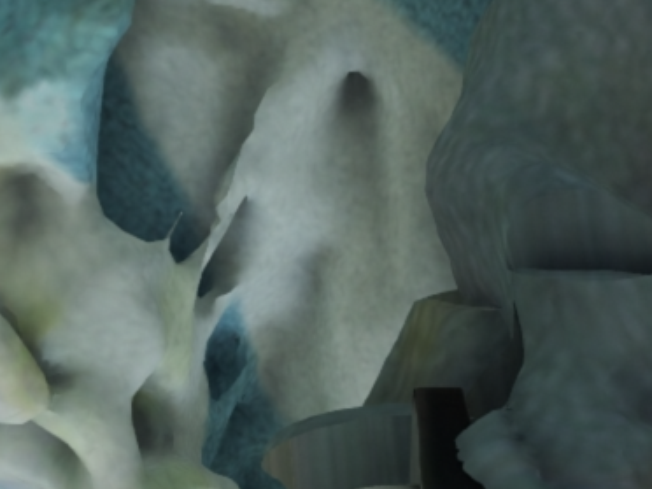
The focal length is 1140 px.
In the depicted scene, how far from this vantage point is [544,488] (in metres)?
0.140

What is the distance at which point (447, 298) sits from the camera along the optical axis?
0.656 feet

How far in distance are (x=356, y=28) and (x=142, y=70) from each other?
5.1 cm

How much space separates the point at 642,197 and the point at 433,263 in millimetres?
76

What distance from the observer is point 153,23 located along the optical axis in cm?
26.7

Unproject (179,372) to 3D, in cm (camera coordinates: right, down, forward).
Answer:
(-3.1, 2.7, 24.6)

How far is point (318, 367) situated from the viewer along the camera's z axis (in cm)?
28.7

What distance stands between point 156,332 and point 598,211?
9.8cm

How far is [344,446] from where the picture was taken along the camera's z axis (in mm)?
181

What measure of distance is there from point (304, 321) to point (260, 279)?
0.021m

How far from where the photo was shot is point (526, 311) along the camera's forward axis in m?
0.164

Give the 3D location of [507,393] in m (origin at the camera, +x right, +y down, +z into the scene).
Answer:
(0.029, 0.024, 0.184)

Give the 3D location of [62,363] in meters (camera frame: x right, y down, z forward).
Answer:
(-0.050, 0.023, 0.219)

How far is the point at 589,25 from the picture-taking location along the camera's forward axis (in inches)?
7.63

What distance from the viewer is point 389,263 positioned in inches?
10.56

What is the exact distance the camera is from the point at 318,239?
0.910ft

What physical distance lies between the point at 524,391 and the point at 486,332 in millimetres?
33

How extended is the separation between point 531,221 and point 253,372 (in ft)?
0.456
